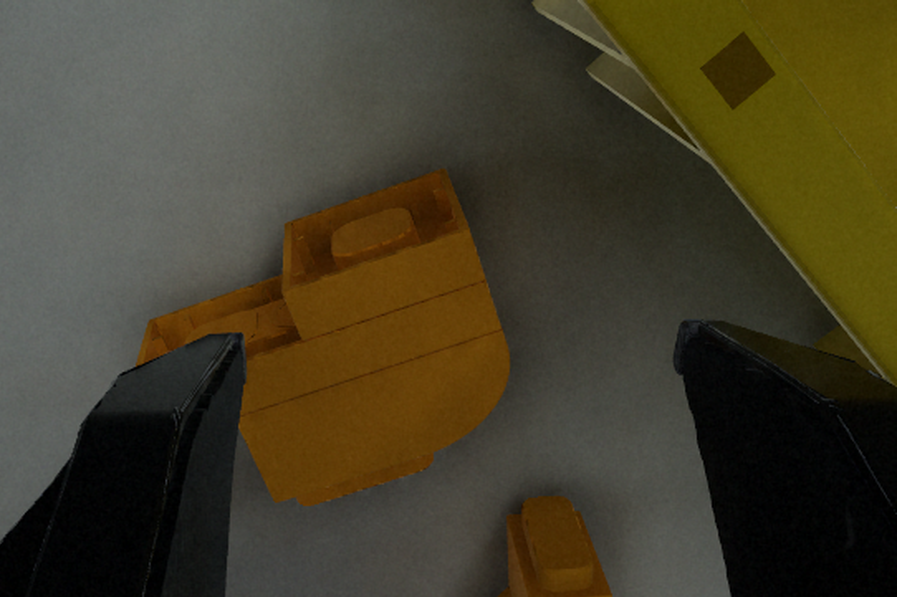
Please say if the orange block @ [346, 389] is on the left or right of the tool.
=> left
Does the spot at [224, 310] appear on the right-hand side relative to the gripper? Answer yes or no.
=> no
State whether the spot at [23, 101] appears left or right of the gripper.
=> left
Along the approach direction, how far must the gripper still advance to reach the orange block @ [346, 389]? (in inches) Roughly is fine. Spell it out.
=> two inches
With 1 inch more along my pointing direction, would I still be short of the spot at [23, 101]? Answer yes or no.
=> yes
